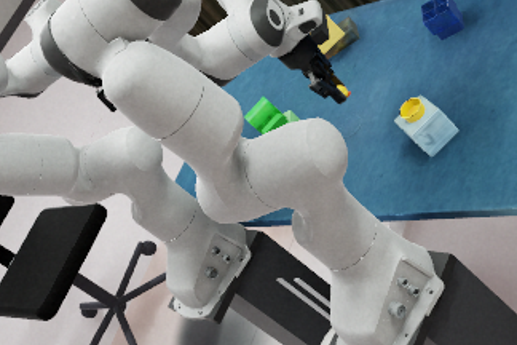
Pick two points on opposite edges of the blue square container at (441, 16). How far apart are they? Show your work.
Physical size ~ 8.5 cm
Edge pixels: (431, 0), (452, 34)
Size in the image = sqrt((452 - 431)**2 + (34 - 0)**2) = 40 px
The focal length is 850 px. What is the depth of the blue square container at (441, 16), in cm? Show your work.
Distance from the camera = focal length * physical size / size in the image = 850 * 8.5 / 40 = 180.6 cm
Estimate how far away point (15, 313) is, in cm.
291.0
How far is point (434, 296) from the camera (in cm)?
133.2
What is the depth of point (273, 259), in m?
1.801
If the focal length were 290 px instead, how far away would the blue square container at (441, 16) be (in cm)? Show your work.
Distance from the camera = focal length * physical size / size in the image = 290 * 8.5 / 40 = 61.6 cm
